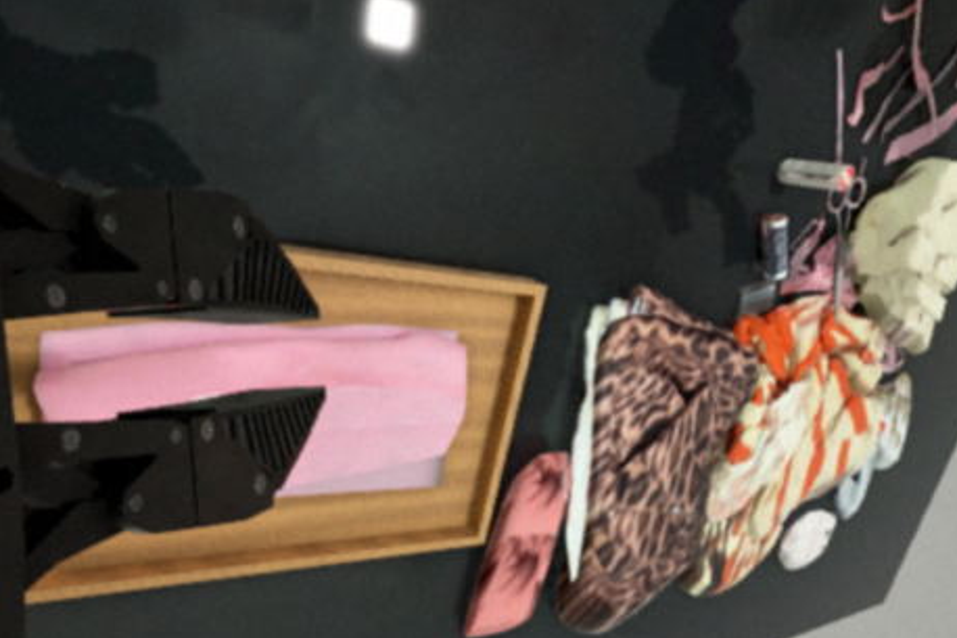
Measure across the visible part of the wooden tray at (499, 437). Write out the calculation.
Actual size ≈ 20.7 cm
Opposite edges: (476, 540), (533, 294)
Size in the image = √((533 - 476)² + (540 - 294)²) = 253 px
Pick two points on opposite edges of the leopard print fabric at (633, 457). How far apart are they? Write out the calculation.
Actual size ≈ 33.6 cm
Opposite edges: (573, 629), (685, 311)
Size in the image = √((685 - 573)² + (629 - 311)²) = 337 px
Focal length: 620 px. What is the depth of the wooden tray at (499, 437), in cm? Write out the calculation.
Depth = focal length · actual size / size in the image = 620 · 20.7 / 253 = 50.7 cm
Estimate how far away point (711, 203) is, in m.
0.530
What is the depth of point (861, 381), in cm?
69.1
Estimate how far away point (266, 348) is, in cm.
36.6
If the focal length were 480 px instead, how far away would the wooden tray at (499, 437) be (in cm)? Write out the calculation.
Depth = focal length · actual size / size in the image = 480 · 20.7 / 253 = 39.3 cm
